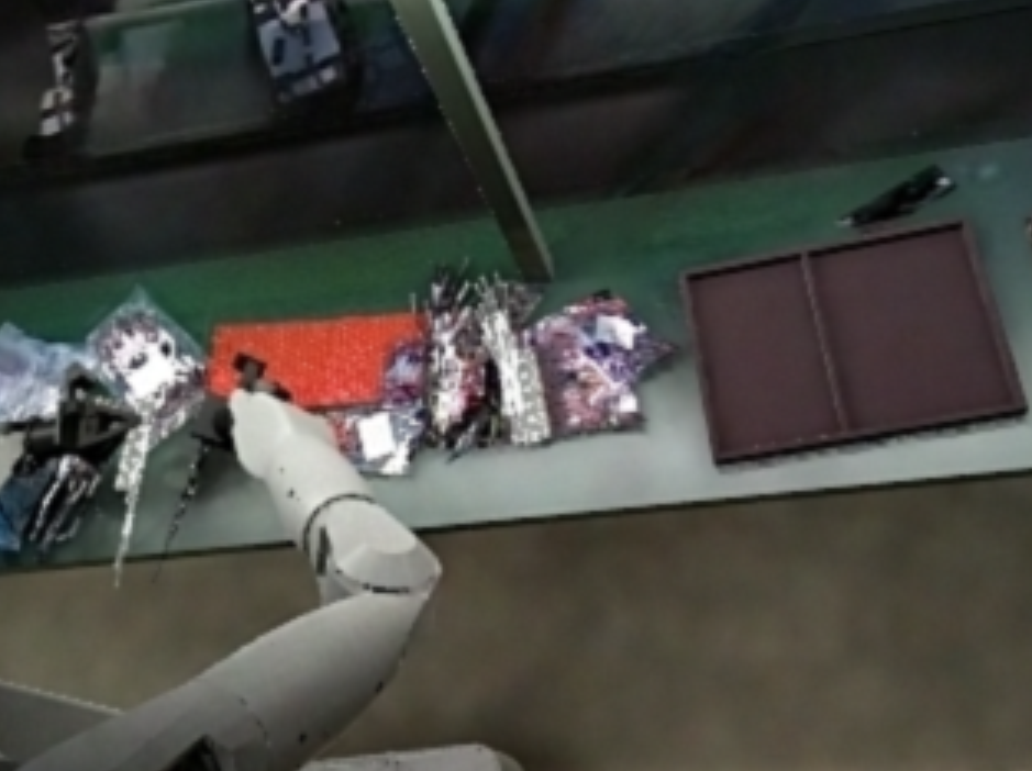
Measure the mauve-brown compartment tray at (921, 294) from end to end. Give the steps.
Real size ≈ 40.1 cm
Edge pixels: (696, 369), (998, 314)
Size in pixels = √((998 - 696)² + (369 - 314)²) = 307 px
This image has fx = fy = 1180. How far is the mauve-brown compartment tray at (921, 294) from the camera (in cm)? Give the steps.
Depth = focal length × real size / size in pixels = 1180 × 40.1 / 307 = 154.1 cm
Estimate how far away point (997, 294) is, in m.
1.586
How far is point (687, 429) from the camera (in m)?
1.612
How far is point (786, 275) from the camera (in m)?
1.666
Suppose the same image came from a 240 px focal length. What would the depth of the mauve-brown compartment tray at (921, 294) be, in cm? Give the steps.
Depth = focal length × real size / size in pixels = 240 × 40.1 / 307 = 31.3 cm
